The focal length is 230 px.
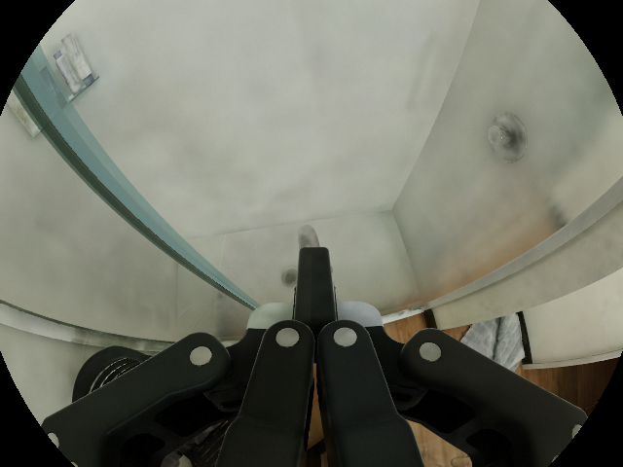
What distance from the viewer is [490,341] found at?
111.1cm

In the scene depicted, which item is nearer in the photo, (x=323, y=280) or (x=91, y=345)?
(x=323, y=280)

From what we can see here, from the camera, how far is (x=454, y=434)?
33 mm

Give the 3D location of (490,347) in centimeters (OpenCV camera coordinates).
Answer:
(122.2, 78.3, 109.4)

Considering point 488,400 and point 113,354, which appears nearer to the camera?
point 488,400

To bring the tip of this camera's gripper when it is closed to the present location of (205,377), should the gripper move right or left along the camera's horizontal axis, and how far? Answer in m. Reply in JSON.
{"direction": "left", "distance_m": 0.022}

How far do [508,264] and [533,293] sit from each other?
0.15m

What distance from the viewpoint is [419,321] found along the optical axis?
1.23 m

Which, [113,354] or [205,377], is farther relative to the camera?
[113,354]

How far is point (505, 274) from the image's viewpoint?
606 mm

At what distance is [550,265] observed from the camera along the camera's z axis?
409 mm

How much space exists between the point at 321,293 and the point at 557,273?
2.583ft

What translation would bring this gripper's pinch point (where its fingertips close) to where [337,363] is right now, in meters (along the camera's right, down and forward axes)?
(0.004, 0.012, -0.051)

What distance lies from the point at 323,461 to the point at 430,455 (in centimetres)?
68.2

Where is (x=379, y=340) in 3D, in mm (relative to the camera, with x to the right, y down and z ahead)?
(16, 26, 50)

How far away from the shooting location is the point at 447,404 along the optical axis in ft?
0.14

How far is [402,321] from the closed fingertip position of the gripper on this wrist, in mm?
1368

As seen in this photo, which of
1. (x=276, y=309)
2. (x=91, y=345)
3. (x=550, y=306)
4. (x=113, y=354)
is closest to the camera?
(x=276, y=309)

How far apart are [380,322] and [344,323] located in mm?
12

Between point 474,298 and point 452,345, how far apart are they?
104.3 centimetres

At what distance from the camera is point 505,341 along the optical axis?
1051mm

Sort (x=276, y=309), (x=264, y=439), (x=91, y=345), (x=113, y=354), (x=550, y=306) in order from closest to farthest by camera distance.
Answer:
(x=264, y=439), (x=276, y=309), (x=113, y=354), (x=91, y=345), (x=550, y=306)

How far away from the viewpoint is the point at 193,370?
1.43 inches

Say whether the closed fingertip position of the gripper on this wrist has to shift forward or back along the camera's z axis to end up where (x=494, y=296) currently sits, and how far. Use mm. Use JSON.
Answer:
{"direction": "forward", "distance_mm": 575}

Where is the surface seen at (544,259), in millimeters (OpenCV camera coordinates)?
(705, 78, 433)

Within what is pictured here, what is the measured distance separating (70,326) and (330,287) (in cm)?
91.9

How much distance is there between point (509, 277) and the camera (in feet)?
1.94
